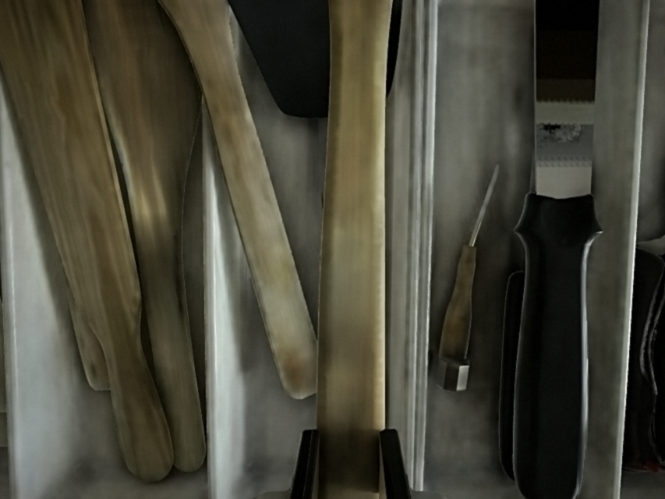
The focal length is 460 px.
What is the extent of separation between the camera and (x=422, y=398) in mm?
208

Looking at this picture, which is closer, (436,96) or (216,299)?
(216,299)

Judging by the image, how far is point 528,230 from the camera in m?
0.187

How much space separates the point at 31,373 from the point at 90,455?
67mm

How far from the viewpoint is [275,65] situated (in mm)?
212

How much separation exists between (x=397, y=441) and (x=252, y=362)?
120 millimetres

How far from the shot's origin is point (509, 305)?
23.4cm

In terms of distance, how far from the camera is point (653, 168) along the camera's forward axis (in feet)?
0.789

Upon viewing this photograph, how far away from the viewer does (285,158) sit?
24.5 centimetres

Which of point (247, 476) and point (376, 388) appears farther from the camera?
point (247, 476)

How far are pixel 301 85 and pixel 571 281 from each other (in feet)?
0.492

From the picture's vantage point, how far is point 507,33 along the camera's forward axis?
23.6 cm

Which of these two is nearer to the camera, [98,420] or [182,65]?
[182,65]

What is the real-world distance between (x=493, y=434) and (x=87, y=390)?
22.6 centimetres

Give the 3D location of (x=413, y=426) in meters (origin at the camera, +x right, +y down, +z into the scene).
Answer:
(0.038, 0.082, 0.210)

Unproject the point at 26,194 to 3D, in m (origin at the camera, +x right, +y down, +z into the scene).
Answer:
(-0.142, -0.025, 0.216)

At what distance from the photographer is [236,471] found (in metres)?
0.239
